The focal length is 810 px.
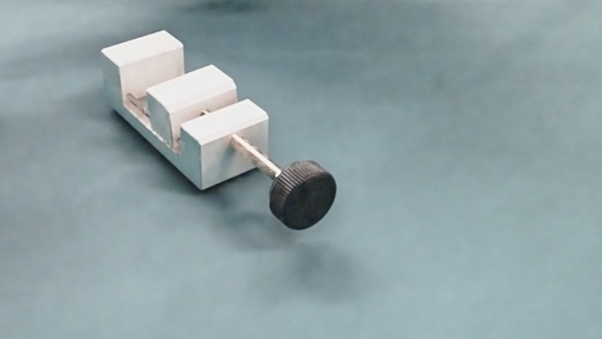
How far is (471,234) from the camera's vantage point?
236 millimetres

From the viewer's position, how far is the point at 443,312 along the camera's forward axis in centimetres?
21.0

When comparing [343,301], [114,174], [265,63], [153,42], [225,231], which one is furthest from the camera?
[265,63]

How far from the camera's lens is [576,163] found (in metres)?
0.265

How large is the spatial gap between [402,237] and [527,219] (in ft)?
0.127

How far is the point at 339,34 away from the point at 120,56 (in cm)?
10.3

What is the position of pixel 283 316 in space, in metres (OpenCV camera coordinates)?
(-0.004, 0.038, 0.208)

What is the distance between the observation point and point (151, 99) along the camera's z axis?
252 millimetres

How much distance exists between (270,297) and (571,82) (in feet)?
0.517

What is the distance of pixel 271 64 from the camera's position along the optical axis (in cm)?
31.5

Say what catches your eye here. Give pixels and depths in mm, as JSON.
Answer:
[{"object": "white block clamp", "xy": [165, 98], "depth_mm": 248}]

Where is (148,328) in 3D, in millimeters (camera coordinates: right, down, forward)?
(-38, 40, 204)

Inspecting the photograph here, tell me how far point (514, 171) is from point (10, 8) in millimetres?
229

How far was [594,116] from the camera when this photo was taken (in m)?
0.288

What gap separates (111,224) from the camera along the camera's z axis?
0.775 feet

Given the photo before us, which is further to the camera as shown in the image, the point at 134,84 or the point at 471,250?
the point at 134,84

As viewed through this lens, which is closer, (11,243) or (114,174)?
(11,243)

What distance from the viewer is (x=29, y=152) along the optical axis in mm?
265
